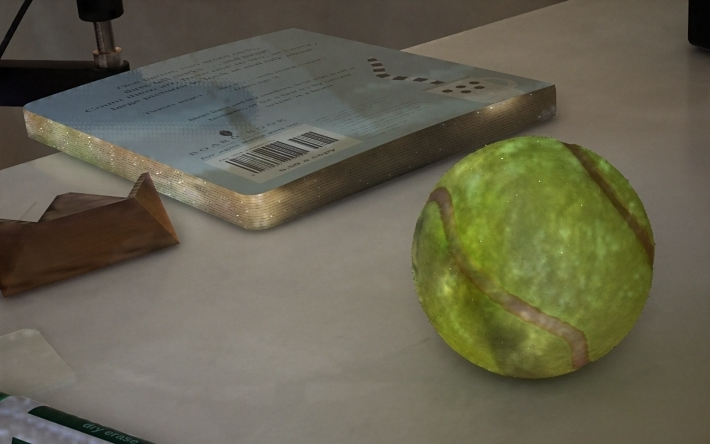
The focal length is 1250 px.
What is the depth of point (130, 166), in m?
0.501
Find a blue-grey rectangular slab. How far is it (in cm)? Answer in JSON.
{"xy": [262, 157], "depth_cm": 47.2}
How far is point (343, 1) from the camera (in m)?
1.040
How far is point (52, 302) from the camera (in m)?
0.405
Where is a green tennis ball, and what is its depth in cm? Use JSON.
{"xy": [538, 244], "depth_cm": 30.1}
